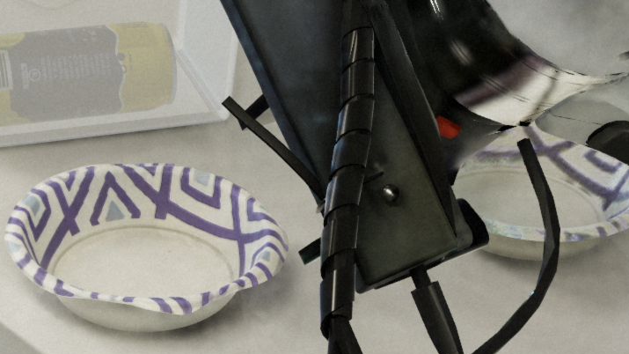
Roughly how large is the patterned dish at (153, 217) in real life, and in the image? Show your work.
True size ≈ 15.1 cm
Opposite edges: (6, 247), (288, 247)
Size in pixels = 288 - 6 = 282 px
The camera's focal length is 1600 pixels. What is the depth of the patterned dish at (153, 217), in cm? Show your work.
Distance = focal length · true size / size in pixels = 1600 · 15.1 / 282 = 85.7 cm
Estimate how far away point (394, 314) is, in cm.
87.0
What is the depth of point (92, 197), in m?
0.915
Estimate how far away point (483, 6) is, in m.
0.552
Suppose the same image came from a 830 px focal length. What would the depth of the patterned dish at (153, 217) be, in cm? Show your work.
Distance = focal length · true size / size in pixels = 830 · 15.1 / 282 = 44.4 cm
